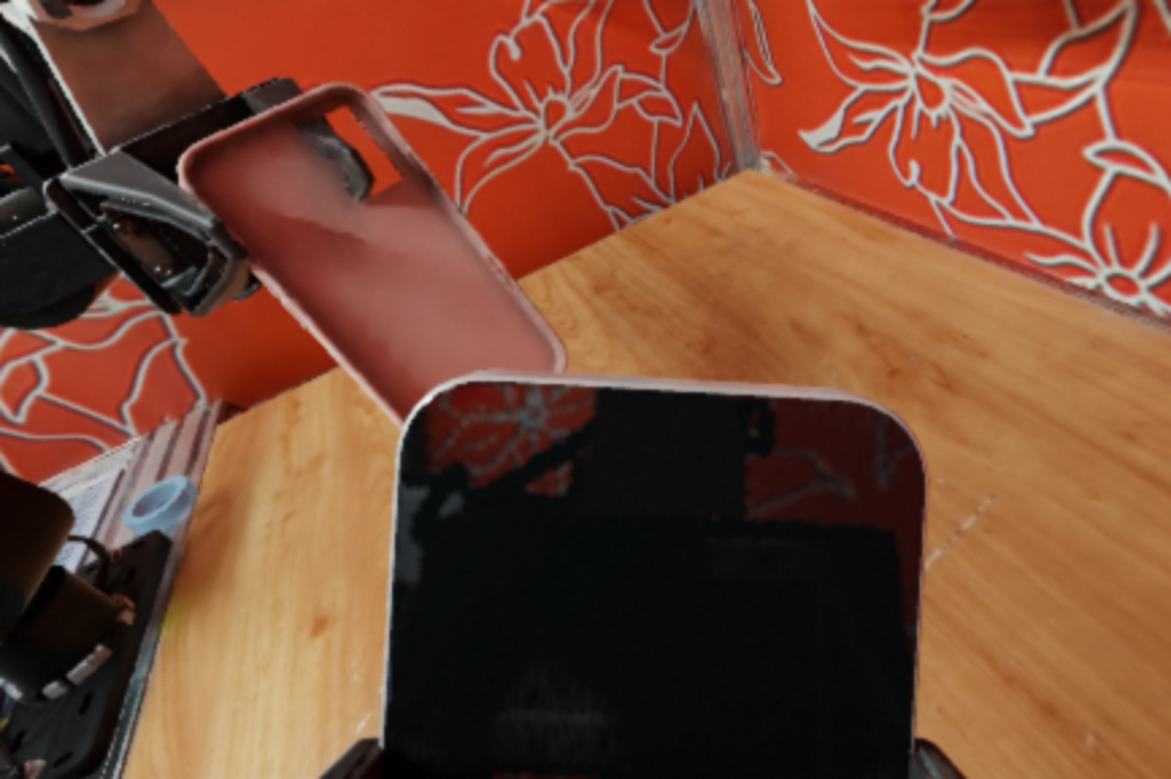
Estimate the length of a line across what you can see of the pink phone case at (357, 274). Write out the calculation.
True span: about 7.8 cm
Endpoints: (297, 321), (453, 200)
Span in the image = sqrt((453 - 297)^2 + (321 - 200)^2) = 197 px
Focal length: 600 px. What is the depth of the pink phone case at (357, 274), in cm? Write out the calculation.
Distance = focal length * true span / span in the image = 600 * 7.8 / 197 = 23.8 cm
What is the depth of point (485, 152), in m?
0.72
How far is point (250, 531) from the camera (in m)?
0.50
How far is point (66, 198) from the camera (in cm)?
22.8
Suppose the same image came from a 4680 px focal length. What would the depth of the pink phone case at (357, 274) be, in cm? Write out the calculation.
Distance = focal length * true span / span in the image = 4680 * 7.8 / 197 = 185.3 cm
